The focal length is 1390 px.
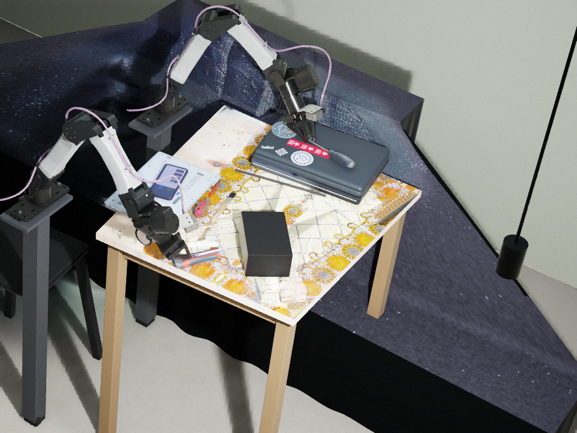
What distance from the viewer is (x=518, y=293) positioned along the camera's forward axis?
14.998 feet

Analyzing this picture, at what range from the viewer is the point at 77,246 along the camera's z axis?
4.576 m

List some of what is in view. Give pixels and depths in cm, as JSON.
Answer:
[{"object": "utility knife", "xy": [214, 253], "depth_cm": 403.0}, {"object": "long screwdriver", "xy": [342, 160], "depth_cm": 434.5}, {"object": "black laptop", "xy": [265, 166], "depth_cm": 438.1}, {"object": "black box", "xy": [267, 252], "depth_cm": 395.7}]

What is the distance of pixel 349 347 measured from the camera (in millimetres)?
4673

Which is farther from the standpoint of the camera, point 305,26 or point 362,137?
point 305,26

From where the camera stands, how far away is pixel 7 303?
16.321ft

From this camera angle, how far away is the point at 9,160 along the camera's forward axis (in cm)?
516.4

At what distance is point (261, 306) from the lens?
391.3 centimetres

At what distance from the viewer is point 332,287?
4.793 metres

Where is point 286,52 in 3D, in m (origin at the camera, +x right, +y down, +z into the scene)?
(-0.007, -0.556, 4.717)

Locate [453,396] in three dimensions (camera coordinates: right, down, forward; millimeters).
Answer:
(538, 586, 4524)

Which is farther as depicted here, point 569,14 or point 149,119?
point 569,14

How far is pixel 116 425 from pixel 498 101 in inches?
75.25

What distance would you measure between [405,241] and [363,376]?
0.481m

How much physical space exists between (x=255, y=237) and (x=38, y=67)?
4.787 ft

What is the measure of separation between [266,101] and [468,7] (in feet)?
3.215

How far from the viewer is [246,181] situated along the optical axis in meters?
4.348

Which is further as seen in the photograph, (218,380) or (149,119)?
(218,380)
